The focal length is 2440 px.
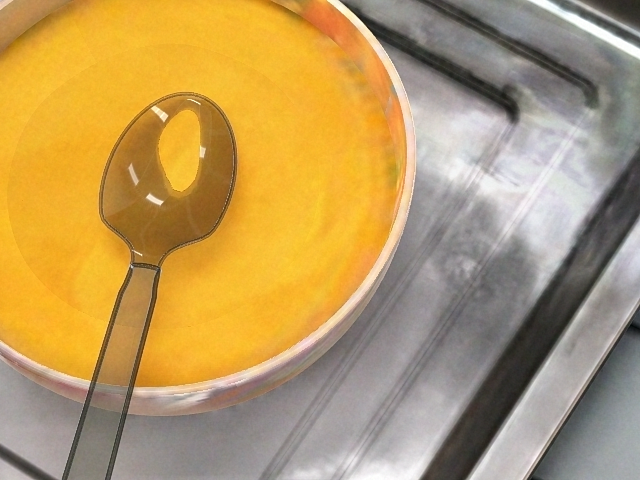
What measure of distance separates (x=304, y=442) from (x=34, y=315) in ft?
0.249

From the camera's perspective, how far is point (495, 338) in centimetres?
59.9

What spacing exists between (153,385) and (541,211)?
118 millimetres

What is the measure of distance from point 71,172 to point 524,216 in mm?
116

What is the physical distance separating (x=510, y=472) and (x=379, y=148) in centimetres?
8.2

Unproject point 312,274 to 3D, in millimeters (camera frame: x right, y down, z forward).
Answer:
(-2, 8, 562)

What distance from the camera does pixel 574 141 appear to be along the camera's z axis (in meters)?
0.620

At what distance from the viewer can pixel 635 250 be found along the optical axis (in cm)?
59.0

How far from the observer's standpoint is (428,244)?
0.609 metres

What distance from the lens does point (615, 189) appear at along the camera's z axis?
61.3 centimetres

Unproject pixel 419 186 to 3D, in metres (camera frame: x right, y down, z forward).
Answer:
(0.025, -0.013, 0.616)

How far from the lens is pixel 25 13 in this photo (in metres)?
0.586

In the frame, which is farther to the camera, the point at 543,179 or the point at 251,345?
the point at 543,179

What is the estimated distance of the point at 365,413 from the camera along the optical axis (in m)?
0.592

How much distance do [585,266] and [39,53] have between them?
0.467ft

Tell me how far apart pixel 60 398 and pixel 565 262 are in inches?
5.08

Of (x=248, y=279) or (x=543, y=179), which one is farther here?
(x=543, y=179)

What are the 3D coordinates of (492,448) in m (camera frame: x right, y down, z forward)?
(0.040, 0.049, 0.571)

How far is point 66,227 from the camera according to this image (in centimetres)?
57.0

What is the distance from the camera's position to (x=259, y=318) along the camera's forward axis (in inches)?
21.96
